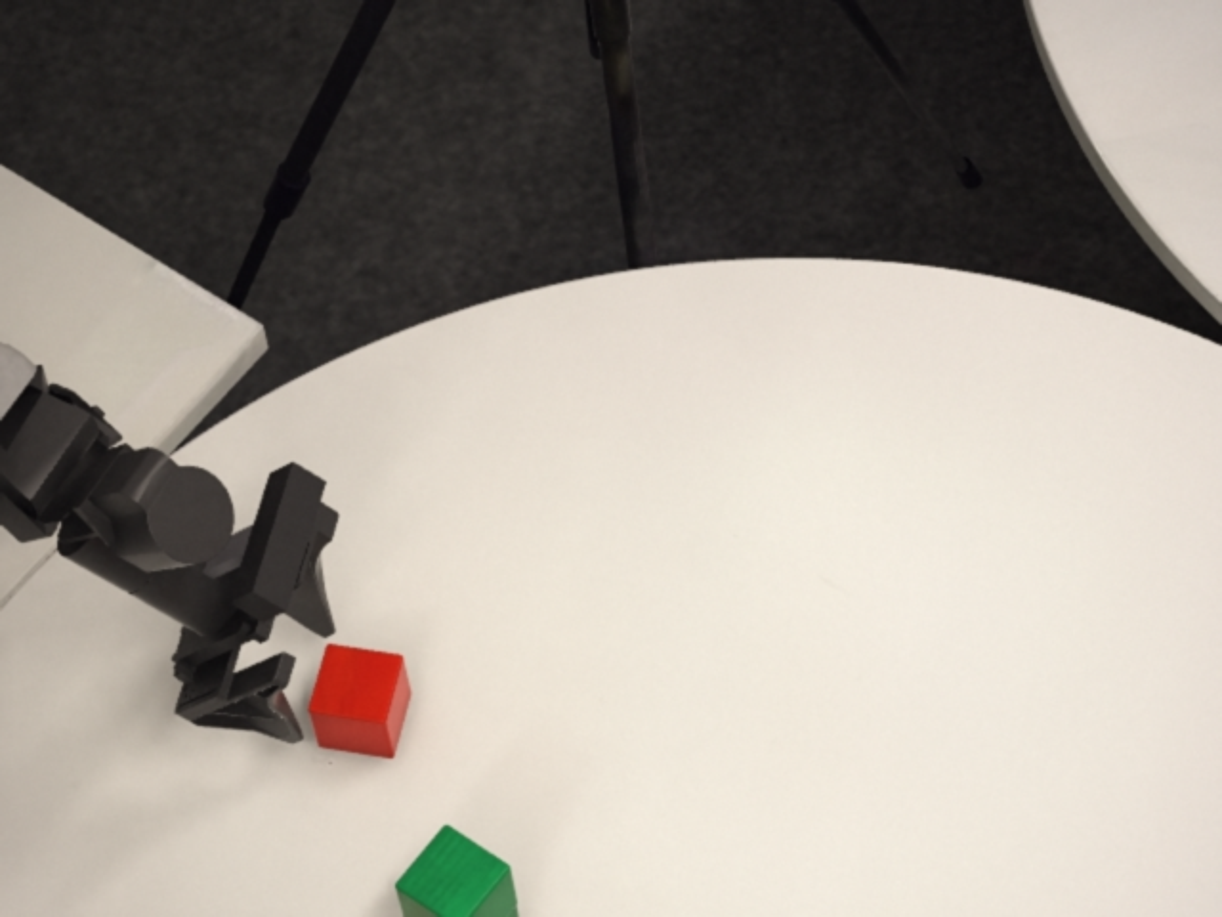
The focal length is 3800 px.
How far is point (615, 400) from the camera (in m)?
2.52
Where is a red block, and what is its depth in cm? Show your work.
Position in the image: (365, 702)
Opposite edges: (351, 752), (368, 649)
Apparent size = √((368 − 351)² + (752 − 649)²) = 104 px
Actual size ≈ 6.7 cm
Distance = focal length × actual size ÷ apparent size = 3800 × 6.7 ÷ 104 = 244.8 cm
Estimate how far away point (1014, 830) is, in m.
2.32
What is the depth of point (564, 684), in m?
2.40
